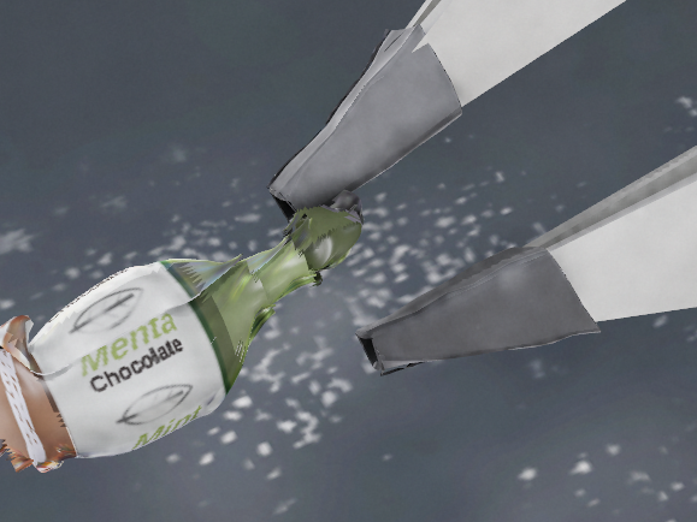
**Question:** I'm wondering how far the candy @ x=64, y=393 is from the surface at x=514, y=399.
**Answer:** The distance is about 17.6 cm.

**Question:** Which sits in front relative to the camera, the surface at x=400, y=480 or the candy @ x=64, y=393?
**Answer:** Looks like the candy @ x=64, y=393.

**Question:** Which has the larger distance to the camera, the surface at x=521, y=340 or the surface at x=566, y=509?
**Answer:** The surface at x=566, y=509, I'd say.

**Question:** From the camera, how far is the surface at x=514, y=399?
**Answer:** Close to 46.0 cm.

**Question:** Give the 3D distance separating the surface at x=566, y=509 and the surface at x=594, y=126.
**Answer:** Approximately 8.6 cm.

